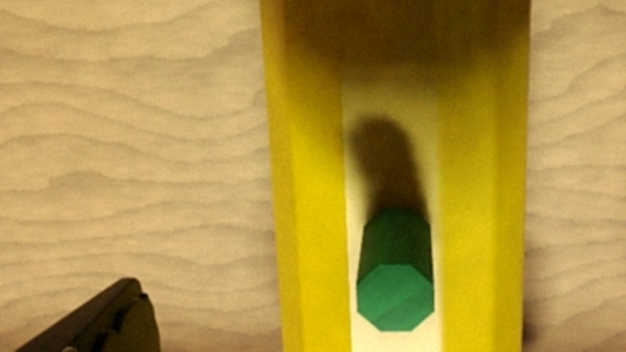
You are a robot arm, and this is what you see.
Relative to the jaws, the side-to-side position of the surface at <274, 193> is 2.0 cm left.
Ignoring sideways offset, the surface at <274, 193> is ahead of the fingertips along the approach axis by 3.4 cm.
